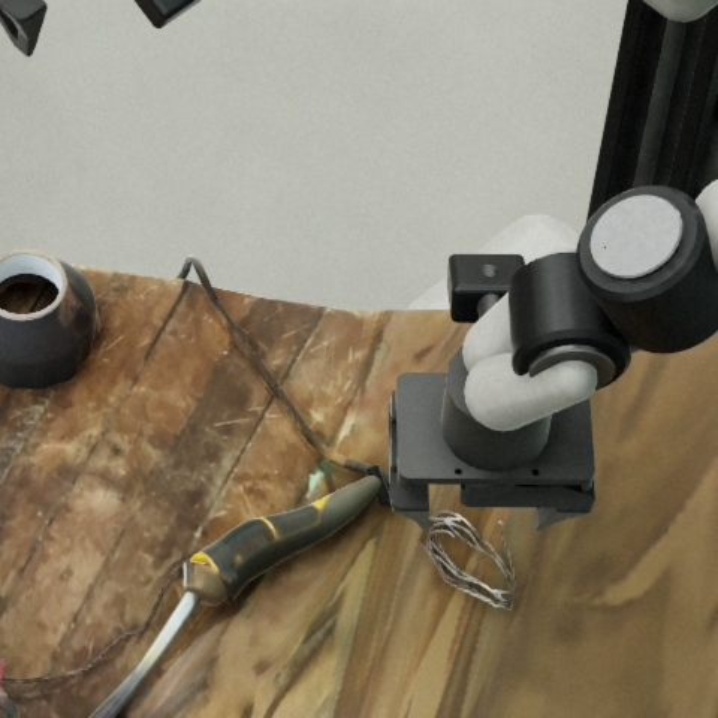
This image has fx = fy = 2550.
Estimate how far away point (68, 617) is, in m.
1.463
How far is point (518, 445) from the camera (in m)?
1.307
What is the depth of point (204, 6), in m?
2.897
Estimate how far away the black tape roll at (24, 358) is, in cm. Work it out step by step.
True span ≈ 8.4 cm
Edge pixels: (32, 250), (32, 388)
Span in the image = 388 - 250 = 138 px
Depth = focal length × true span / span in the image = 2550 × 8.4 / 138 = 155.2 cm
